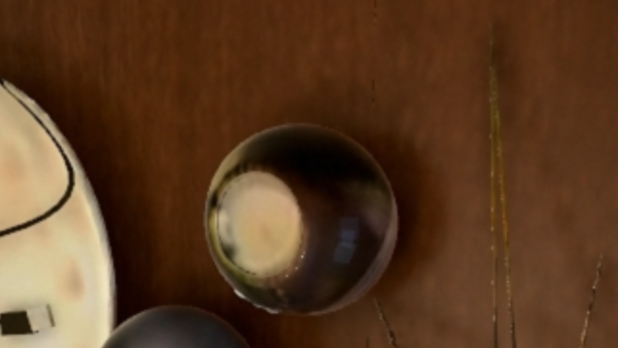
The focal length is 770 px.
The true width of the round candle holder near [281, 195] is 0.07 metres.
